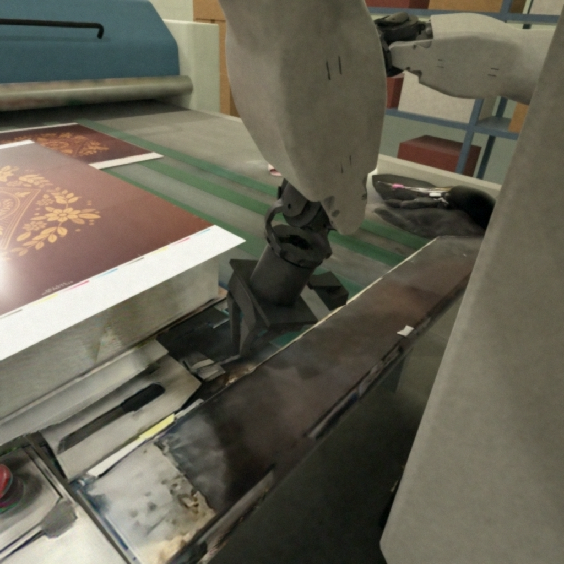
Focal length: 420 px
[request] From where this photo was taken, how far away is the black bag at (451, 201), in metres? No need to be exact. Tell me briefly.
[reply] The depth is 0.93 metres.
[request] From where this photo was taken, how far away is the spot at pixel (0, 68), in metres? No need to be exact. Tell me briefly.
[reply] The depth is 1.37 metres.
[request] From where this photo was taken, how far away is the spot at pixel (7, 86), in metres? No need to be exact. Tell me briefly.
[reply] The depth is 1.34 metres.
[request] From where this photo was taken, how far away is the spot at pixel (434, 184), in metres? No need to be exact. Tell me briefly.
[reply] The depth is 1.18 metres.
